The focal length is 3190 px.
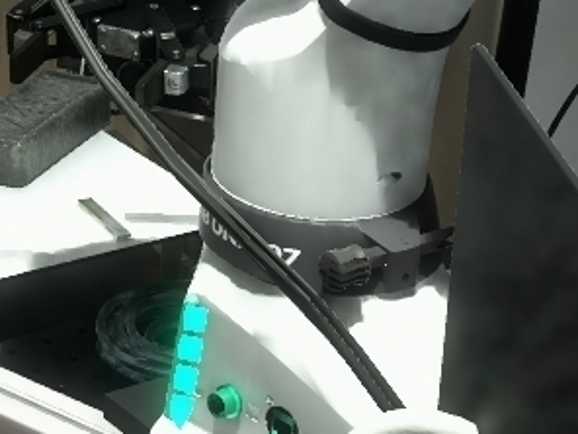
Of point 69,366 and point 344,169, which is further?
point 69,366

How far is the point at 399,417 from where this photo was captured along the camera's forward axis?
4.655ft

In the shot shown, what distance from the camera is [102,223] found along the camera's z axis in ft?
6.16

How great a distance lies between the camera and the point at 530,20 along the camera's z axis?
1944 mm

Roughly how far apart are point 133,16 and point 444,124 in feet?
2.05

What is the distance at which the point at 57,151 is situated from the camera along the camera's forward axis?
6.442 feet

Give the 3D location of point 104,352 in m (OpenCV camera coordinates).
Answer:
(-0.106, 0.078, 1.830)

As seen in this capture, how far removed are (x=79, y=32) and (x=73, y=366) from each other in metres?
0.39

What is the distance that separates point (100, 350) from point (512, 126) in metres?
0.54

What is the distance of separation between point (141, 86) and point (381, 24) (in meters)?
0.49

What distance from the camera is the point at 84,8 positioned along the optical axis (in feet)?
6.80

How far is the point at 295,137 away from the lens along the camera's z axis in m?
1.56

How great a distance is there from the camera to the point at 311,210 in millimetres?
1579

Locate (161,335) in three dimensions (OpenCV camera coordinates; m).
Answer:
(-0.075, 0.069, 1.866)

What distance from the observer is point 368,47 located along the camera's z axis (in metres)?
1.54

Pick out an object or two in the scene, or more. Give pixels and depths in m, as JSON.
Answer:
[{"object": "dark grey oblong block", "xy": [16, 133], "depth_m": 1.938}]
